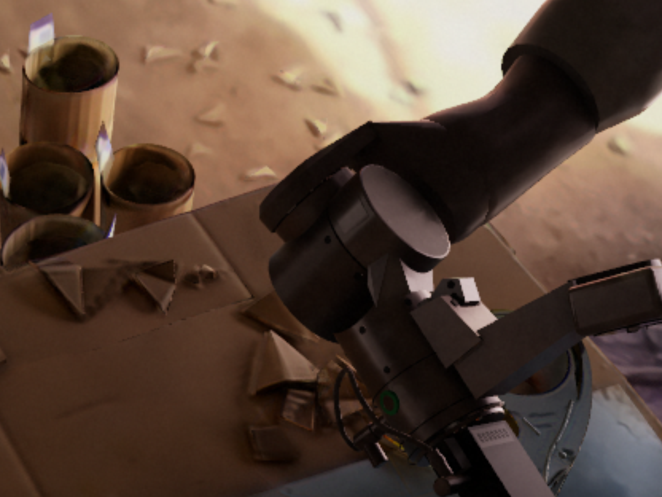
From the lens, the spot at (134,469) is about 38.4 in away.
From the lens, the spot at (94,249) is about 43.6 in away.
From the lens, the spot at (333,419) is about 40.0 in away.
From the lens, the spot at (519,104) is about 33.6 in away.
From the lens, the spot at (572,113) is about 34.0 in away.
From the lens, the spot at (379,225) is about 30.5 in away.
